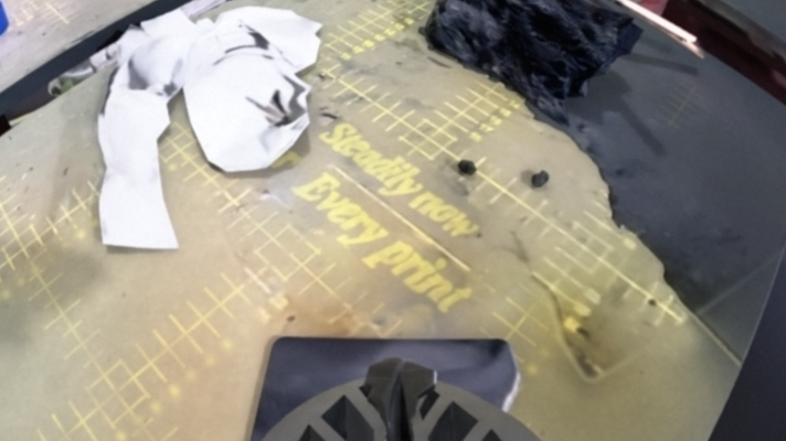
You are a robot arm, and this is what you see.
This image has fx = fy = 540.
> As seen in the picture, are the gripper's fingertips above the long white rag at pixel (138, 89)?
no
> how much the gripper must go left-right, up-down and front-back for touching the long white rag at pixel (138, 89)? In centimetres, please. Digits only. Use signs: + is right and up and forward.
(-14.5, 7.7, 19.6)
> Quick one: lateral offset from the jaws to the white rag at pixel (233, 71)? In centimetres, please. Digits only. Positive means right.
-8.6
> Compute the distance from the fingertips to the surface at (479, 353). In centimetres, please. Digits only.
10.3
